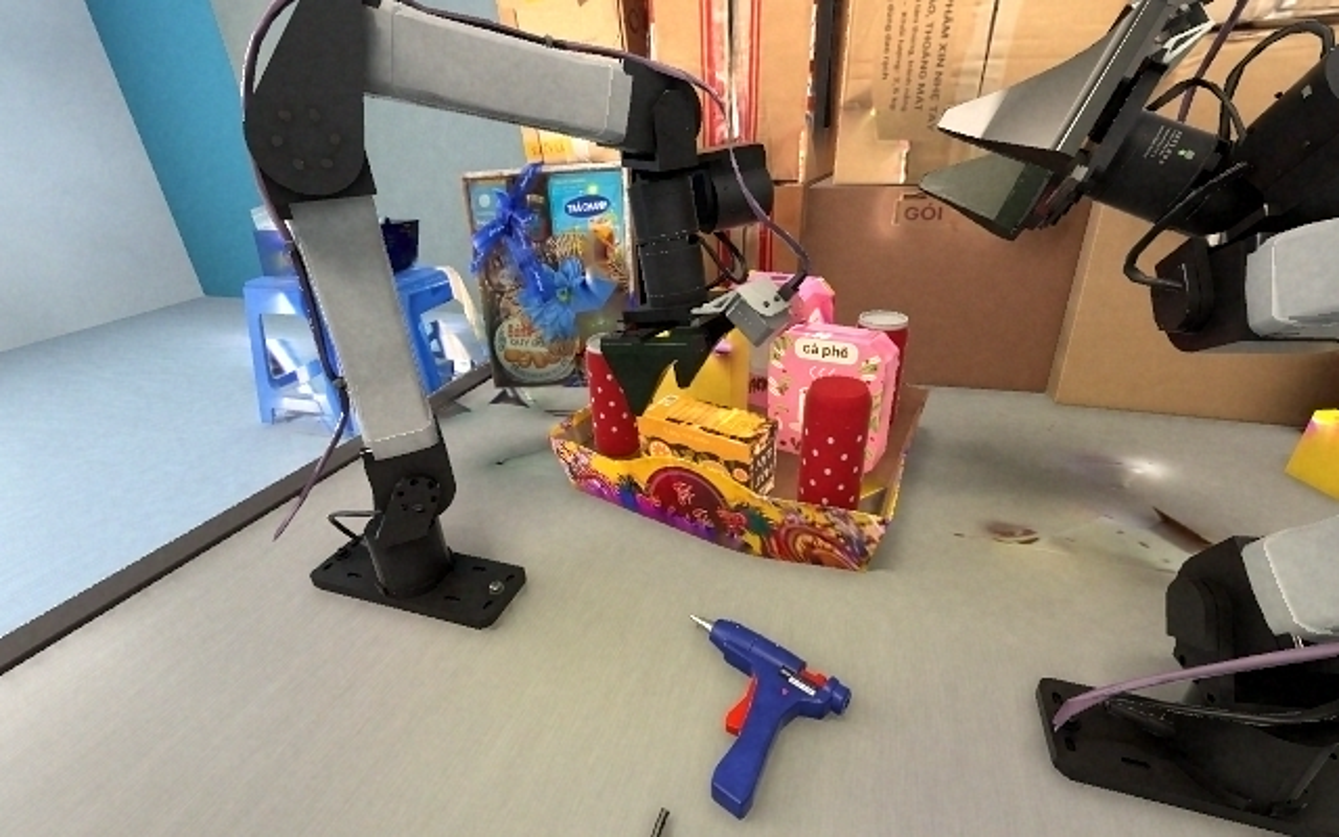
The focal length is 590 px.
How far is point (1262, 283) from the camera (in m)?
0.32
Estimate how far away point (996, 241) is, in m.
0.79
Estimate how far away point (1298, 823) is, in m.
0.33
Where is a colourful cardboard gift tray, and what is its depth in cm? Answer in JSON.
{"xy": [691, 503], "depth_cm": 57.8}
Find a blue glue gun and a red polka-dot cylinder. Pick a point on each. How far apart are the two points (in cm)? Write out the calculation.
Blue glue gun: pixel (745, 647), depth ≈ 45.0 cm
Red polka-dot cylinder: pixel (833, 457), depth ≈ 51.4 cm
Difference in the image plane ≈ 16.5 cm
Depth difference = 51.4 - 45.0 = 6.4 cm
Total distance = √(difference in the image plane² + depth difference²) = √(16.5² + 6.4²) = 17.7 cm
